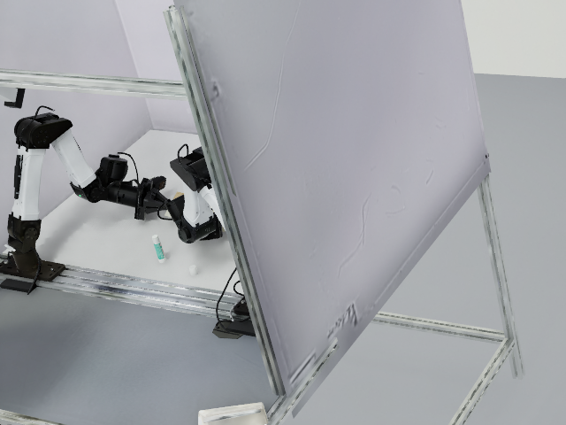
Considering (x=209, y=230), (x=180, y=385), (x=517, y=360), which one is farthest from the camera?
(x=517, y=360)

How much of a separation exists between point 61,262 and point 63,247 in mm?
80

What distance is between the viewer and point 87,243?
4.152 m

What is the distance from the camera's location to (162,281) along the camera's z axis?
12.769 ft

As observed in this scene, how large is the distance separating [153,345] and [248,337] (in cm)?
24.0

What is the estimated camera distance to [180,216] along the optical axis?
3.844m

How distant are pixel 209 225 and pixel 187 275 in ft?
0.543

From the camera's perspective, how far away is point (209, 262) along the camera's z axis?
12.855 feet

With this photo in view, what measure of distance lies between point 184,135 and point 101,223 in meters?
0.491

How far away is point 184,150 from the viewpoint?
450.8 cm

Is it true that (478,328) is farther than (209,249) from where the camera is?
Yes

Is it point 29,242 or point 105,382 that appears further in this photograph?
point 29,242

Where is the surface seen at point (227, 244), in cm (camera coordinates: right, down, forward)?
(-14.6, 8.5, 397.4)

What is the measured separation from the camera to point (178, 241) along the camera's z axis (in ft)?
13.285

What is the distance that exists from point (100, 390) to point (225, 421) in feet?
1.349

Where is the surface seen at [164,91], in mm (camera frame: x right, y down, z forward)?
(-240, -245, 3066)

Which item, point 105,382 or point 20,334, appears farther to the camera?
point 20,334

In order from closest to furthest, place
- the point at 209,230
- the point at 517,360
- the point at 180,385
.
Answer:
the point at 180,385 < the point at 209,230 < the point at 517,360

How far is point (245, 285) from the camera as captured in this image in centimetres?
320.7

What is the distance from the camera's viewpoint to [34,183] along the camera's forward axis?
3.976 metres

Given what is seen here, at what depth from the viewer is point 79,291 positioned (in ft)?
12.882

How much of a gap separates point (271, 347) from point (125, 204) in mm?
1014

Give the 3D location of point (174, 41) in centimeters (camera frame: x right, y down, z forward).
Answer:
(-20.9, -33.1, 291.8)
